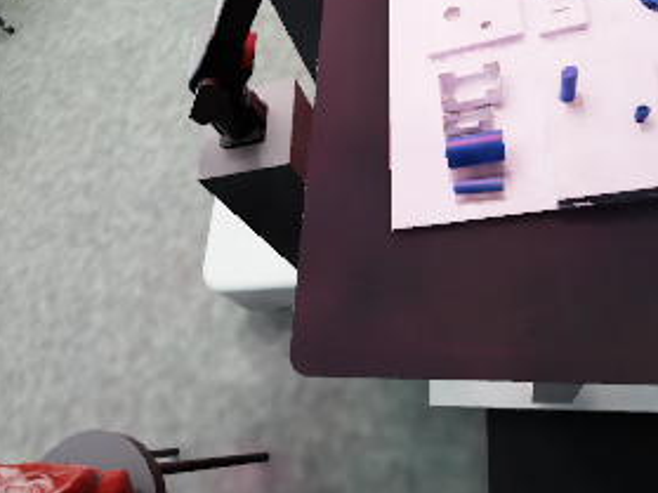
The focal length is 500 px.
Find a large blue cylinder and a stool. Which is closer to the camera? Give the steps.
Large blue cylinder: pixel (456, 159), depth ≈ 53.0 cm
Stool: pixel (152, 491), depth ≈ 89.0 cm
Depths: 53.0 < 89.0
Closer to the camera: large blue cylinder
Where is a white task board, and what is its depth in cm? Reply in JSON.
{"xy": [451, 55], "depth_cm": 61.1}
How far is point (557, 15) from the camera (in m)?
0.568
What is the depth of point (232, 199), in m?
0.743
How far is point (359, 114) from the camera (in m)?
0.637
